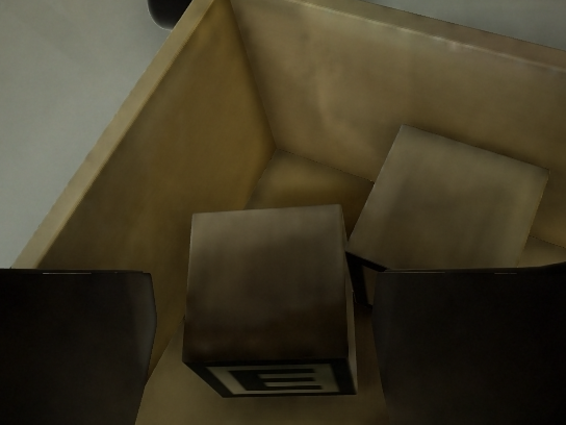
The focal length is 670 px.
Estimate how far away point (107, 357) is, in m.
0.084
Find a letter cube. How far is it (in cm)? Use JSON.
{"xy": [253, 300], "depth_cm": 11.9}
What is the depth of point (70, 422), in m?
0.071
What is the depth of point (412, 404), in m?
0.085
